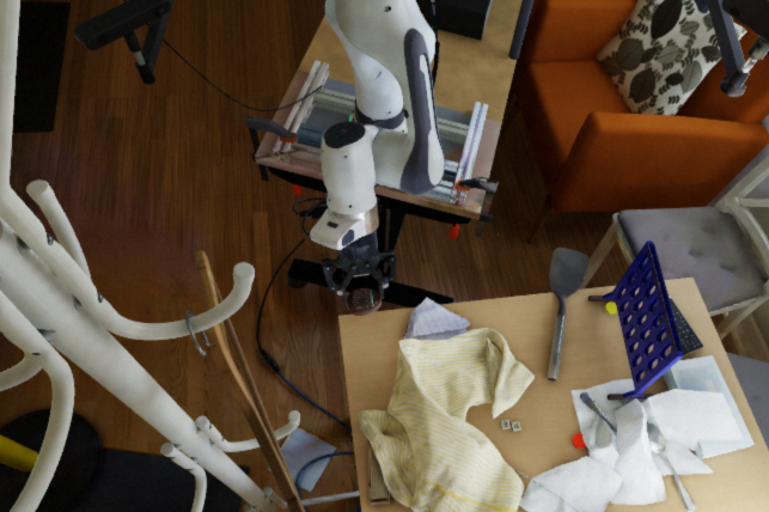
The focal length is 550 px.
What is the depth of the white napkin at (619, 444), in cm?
117.1
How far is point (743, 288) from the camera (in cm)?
174.7
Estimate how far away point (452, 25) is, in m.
1.720
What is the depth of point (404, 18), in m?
0.839
